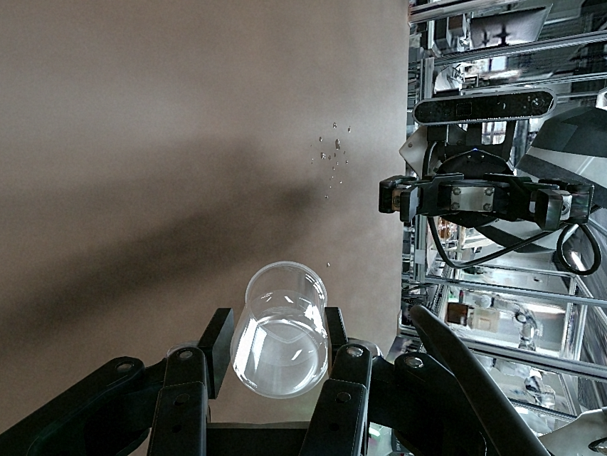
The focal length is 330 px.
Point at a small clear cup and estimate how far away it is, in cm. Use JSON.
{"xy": [286, 350], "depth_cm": 13.9}
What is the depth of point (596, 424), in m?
0.534
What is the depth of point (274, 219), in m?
0.476
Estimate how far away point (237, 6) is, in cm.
37.5
